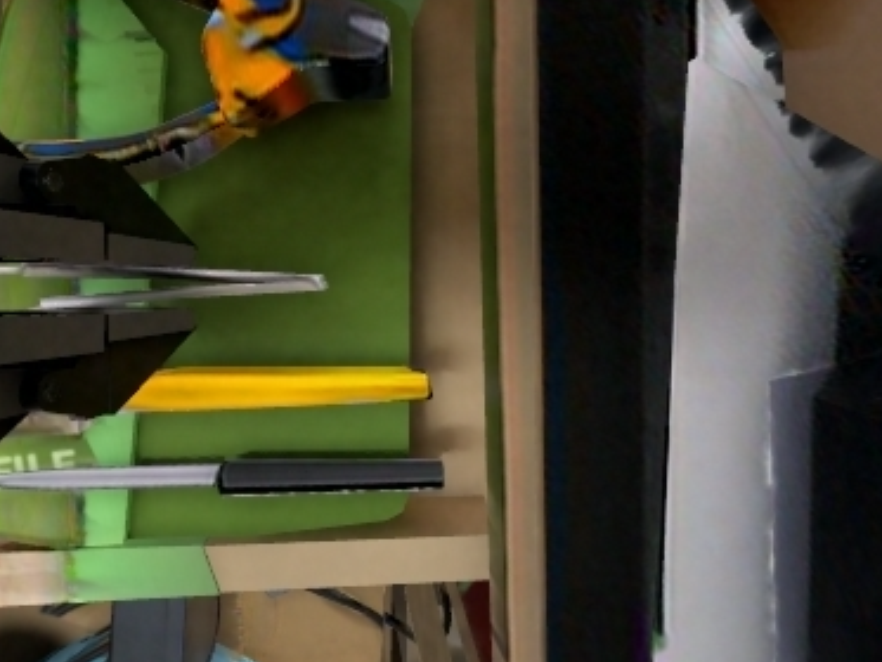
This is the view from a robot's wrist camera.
Are you pointing at the yellow brush at (237,386) closely enough that the miss is under 1 in? Write 1 for yes and 0 for no.
0

does the black screwdriver at (178,476) fall within 1 in of gripper tips
Write 1 for yes and 0 for no.
0

